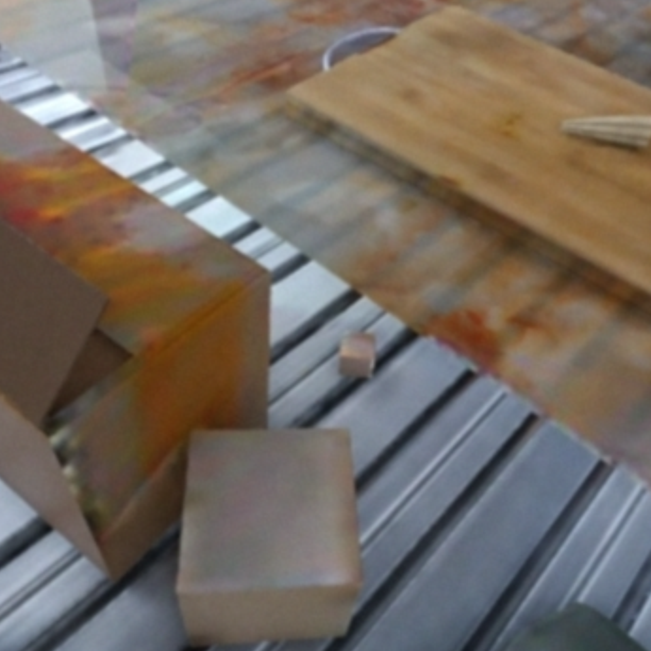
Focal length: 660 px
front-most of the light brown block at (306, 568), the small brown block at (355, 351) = light brown block
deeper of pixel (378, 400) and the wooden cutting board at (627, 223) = wooden cutting board at (627, 223)
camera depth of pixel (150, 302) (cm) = 21.1
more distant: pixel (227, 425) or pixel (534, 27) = pixel (534, 27)
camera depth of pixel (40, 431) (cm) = 18.1
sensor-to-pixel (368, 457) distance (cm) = 30.8
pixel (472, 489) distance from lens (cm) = 31.4
